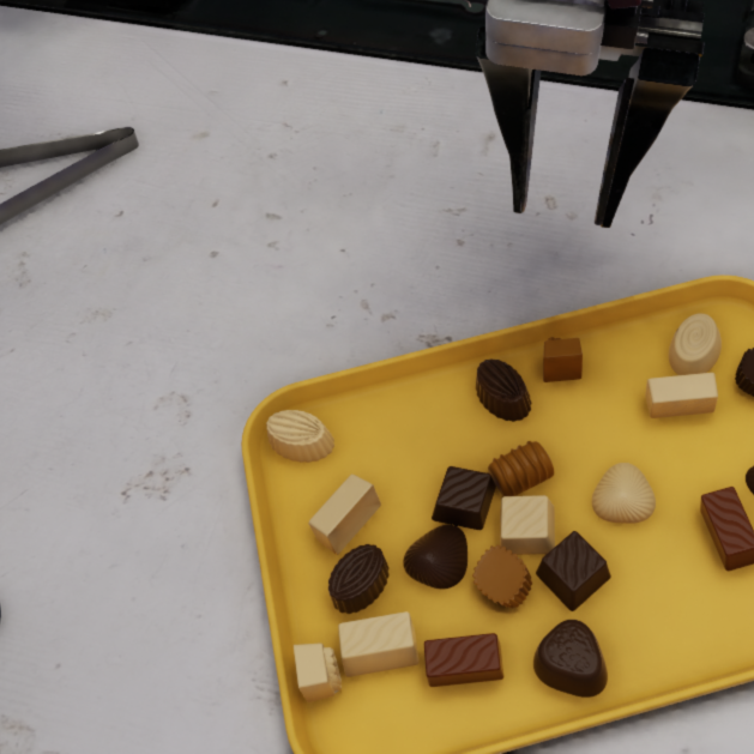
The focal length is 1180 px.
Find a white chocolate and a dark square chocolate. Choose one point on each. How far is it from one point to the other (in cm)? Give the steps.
White chocolate: at (366, 640), depth ≈ 55.2 cm
Dark square chocolate: at (462, 502), depth ≈ 59.4 cm
Gap across the image ≈ 7.3 cm
Depth gap = 59.4 - 55.2 = 4.2 cm
Distance = √(gap across the image² + depth gap²) = √(7.3² + 4.2²) = 8.4 cm
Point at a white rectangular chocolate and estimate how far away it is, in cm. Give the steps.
Location: (347, 499)
Edge pixels: (320, 541), (371, 484)
Apparent span = √((371 - 320)² + (541 - 484)²) = 76 px
Real span ≈ 3.9 cm
Distance from the camera = focal length × real span / apparent span = 1180 × 3.9 / 76 = 60.6 cm
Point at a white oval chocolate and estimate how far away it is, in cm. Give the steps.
Location: (695, 332)
Edge pixels: (670, 344), (721, 344)
Apparent span = 721 - 670 = 51 px
Real span ≈ 2.9 cm
Distance from the camera = focal length × real span / apparent span = 1180 × 2.9 / 51 = 67.1 cm
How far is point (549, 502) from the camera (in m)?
0.595
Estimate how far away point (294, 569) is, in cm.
59.6
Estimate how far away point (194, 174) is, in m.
0.780
